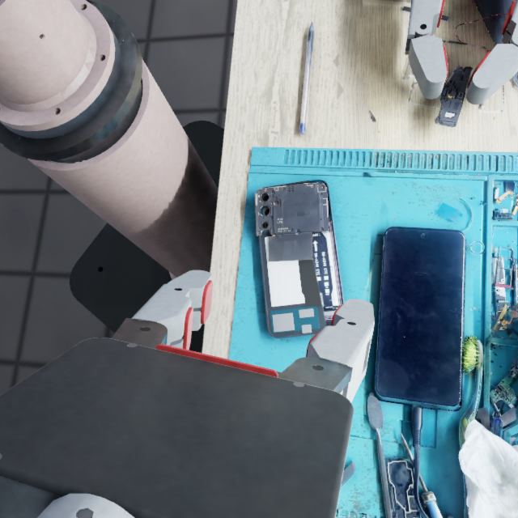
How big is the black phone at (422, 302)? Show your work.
Real span ~ 16.0 cm
Edges: (417, 402), (426, 228)
Apparent span = sqrt((426 - 417)**2 + (402 - 228)**2) = 174 px
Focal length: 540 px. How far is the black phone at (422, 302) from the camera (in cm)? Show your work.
Distance = focal length * real span / apparent span = 540 * 16.0 / 174 = 49.7 cm
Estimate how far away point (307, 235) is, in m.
0.541
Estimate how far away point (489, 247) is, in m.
0.505
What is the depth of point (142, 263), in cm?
114.1
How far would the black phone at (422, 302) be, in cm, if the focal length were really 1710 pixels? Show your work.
Distance = focal length * real span / apparent span = 1710 * 16.0 / 174 = 157.2 cm
